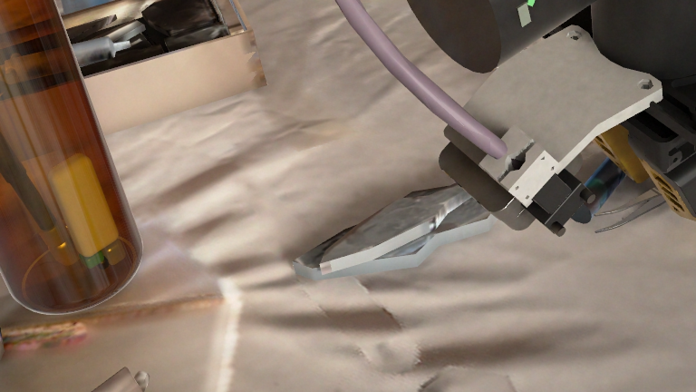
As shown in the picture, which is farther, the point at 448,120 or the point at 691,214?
the point at 691,214

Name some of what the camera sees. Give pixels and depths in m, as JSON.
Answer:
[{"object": "syringe", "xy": [91, 48], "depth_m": 0.655}, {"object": "wooden tray", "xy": [169, 83], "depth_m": 0.647}]

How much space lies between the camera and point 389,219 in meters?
0.523

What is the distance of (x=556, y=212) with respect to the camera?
42.4 cm

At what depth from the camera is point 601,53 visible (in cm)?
44.0

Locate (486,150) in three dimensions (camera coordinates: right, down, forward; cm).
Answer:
(4.9, -1.6, 39.9)

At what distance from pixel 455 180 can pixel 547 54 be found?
6.1 centimetres

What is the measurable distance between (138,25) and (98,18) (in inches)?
1.43

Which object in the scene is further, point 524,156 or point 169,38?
point 169,38

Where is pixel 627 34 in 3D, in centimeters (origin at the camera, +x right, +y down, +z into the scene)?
(10.4, -6.0, 41.7)

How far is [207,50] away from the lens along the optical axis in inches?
25.32

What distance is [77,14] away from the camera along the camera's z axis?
0.701m

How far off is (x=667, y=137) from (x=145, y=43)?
35.4 cm

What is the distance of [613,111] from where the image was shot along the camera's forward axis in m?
0.415

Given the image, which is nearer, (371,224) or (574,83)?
(574,83)

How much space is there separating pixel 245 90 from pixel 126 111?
0.071 metres

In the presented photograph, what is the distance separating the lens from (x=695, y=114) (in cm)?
41.1

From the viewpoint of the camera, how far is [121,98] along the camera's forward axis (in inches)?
25.33
